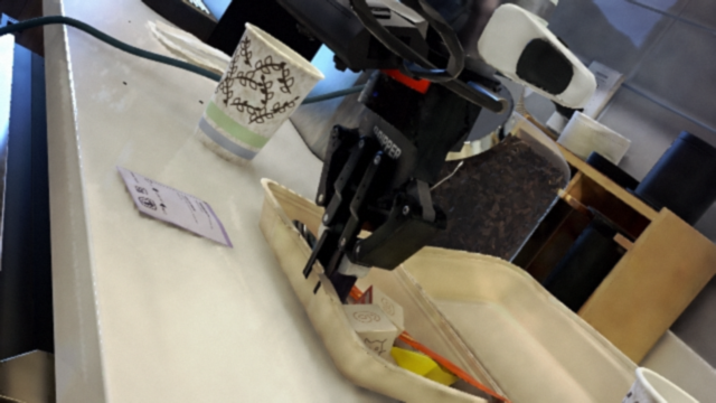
In the comparison between the point at (304, 148) and the dark cable at (28, 24), the closer to the camera is the dark cable at (28, 24).
The camera sees the white crumpled napkin at (190, 41) at a depth of 1.075 meters.
The real-world distance between the coffee cup at (235, 133) and the pale purple packet at (143, 191) is approximately 0.207 meters.
Straight-line distance, the dark cable at (28, 24) to the white crumpled napkin at (190, 41): 0.323 meters.
The straight-line distance between the point at (706, 160) and the point at (116, 197) is 0.558 meters.
A straight line from the point at (304, 148) to the point at (658, 243) would be 0.464 meters long.
